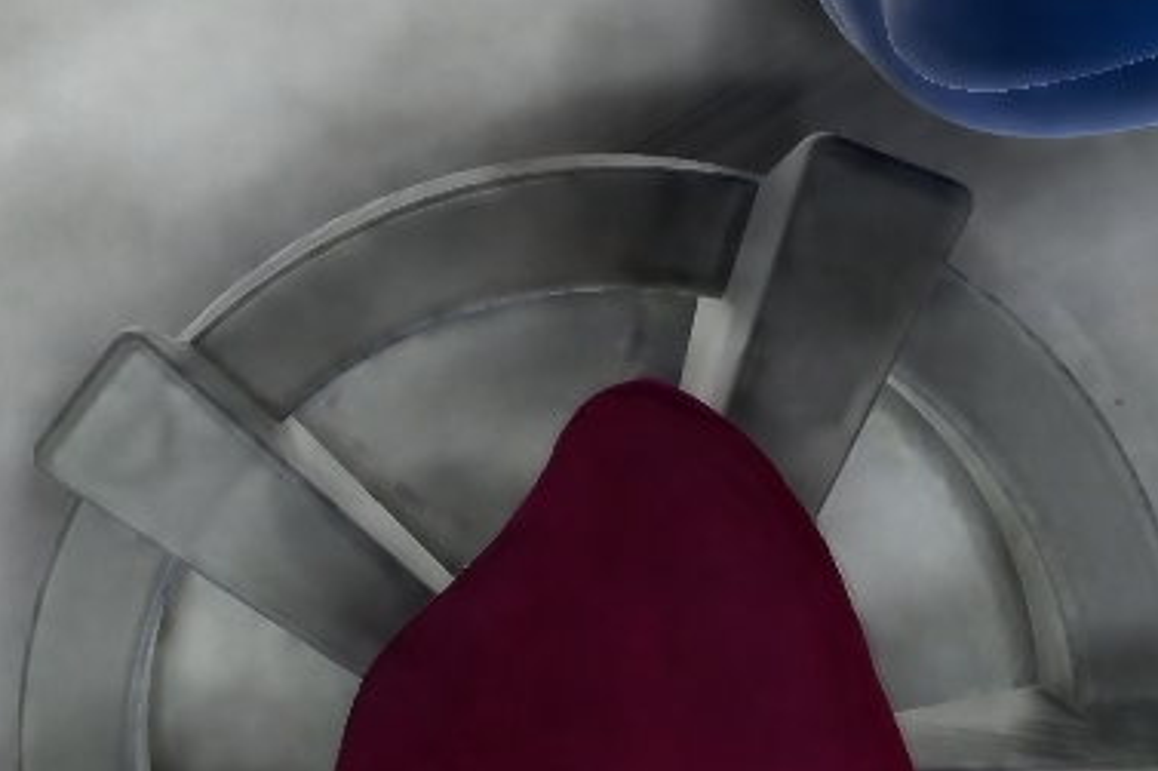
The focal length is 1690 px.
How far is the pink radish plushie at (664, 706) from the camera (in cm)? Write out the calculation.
Actual size ~ 4.7 cm
Endpoints: (347, 706), (896, 706)
Size in pixels = 896 - 347 = 549 px
Depth = focal length * actual size / size in pixels = 1690 * 4.7 / 549 = 14.5 cm
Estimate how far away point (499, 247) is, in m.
0.178
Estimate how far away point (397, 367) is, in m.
0.188
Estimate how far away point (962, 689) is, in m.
0.191
